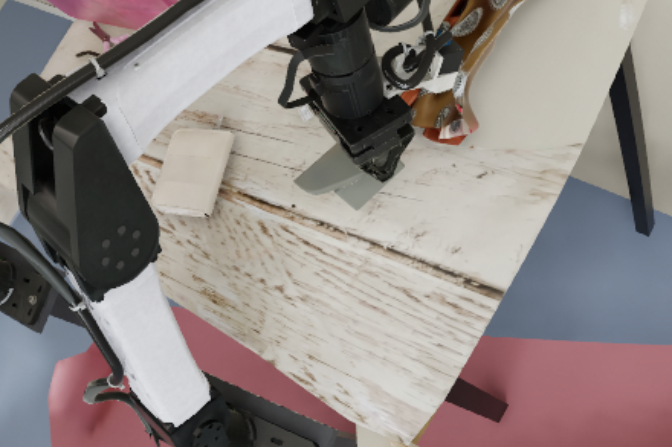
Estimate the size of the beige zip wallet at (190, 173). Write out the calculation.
Physical span ≈ 11.5 cm
Edges: (178, 214), (204, 129)
Span in pixels = √((204 − 178)² + (214 − 129)²) = 89 px
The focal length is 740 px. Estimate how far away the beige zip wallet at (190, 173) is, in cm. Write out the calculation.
Distance from the camera = focal length × physical span ÷ span in pixels = 740 × 11.5 ÷ 89 = 95.6 cm
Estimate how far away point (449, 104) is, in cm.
77.8
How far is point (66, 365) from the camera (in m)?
1.39
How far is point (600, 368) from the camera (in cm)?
93.1
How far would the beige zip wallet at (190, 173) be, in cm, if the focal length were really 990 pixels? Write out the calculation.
Distance from the camera = focal length × physical span ÷ span in pixels = 990 × 11.5 ÷ 89 = 127.9 cm
